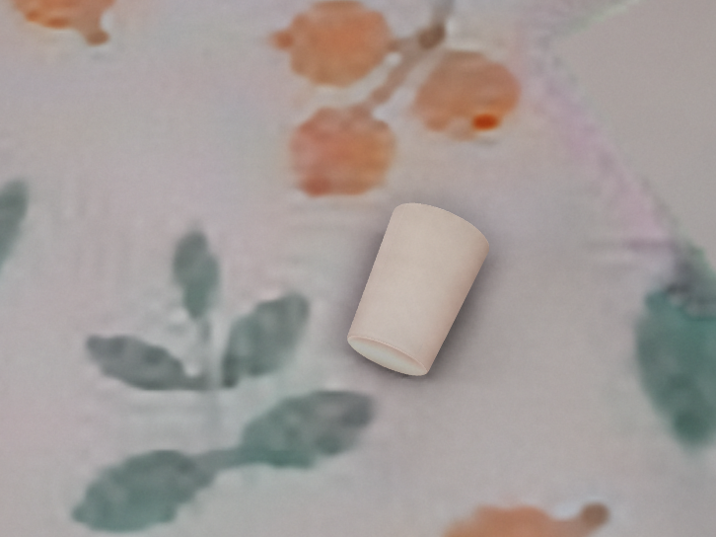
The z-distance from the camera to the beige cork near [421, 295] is 23.0 cm.
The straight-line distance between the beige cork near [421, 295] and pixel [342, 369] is 2.5 cm.
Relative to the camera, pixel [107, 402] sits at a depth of 24.3 cm.
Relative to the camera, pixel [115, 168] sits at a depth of 26.3 cm.
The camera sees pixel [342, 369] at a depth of 24.5 cm.
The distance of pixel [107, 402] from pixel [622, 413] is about 9.6 cm.
